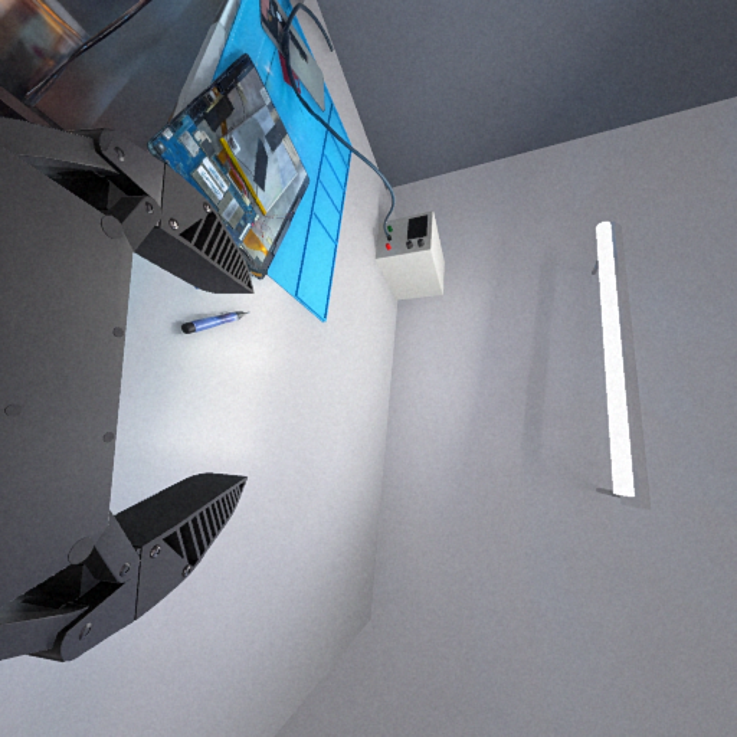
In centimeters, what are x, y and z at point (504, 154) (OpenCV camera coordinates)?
(50.5, -79.4, 108.5)

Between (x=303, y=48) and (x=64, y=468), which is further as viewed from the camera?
(x=303, y=48)

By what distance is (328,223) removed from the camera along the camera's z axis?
1.891ft

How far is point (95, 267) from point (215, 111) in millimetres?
389

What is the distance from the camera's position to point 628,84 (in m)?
0.859

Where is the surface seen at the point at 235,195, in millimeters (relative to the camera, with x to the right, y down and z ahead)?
(-159, -207, 349)

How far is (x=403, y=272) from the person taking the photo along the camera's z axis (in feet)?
2.804

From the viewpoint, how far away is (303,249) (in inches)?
19.41

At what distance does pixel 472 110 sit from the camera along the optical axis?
0.960 meters

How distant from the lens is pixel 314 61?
0.525 metres

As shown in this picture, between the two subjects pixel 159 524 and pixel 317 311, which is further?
pixel 317 311

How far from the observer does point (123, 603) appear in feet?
0.278

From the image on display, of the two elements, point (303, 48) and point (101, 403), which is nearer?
point (101, 403)

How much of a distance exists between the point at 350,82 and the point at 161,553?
4.164 ft

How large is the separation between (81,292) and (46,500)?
41 millimetres

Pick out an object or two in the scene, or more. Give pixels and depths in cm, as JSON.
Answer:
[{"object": "opened tablet", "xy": [213, 169], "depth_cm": 32.0}, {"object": "blue handled precision screwdriver", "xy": [205, 324], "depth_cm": 30.8}, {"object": "thick dark cable", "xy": [291, 16], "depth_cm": 45.5}]

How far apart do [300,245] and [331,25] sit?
2.640 feet

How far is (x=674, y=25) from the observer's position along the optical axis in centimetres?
74.1
